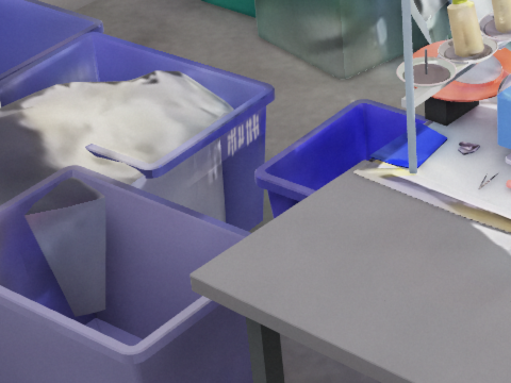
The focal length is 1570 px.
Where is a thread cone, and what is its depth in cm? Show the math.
Pixel: (471, 33)
Endpoints: (451, 30), (478, 25)
Size in pixels = √((478 − 451)² + (30 − 25)²) = 27 px
Real size ≈ 6.0 cm
Distance = focal length × real size / size in pixels = 1570 × 6.0 / 27 = 348.9 cm
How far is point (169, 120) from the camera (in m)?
4.265
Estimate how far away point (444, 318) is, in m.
2.930
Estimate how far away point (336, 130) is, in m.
4.202
